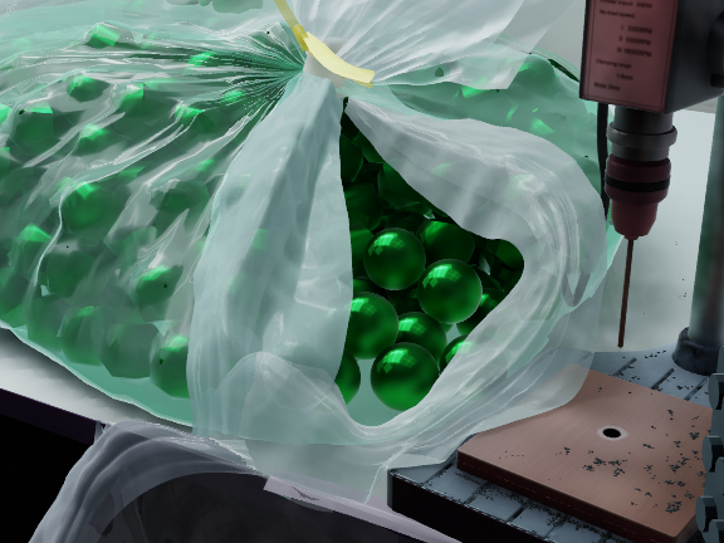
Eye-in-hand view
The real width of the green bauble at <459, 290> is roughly 0.038 m.
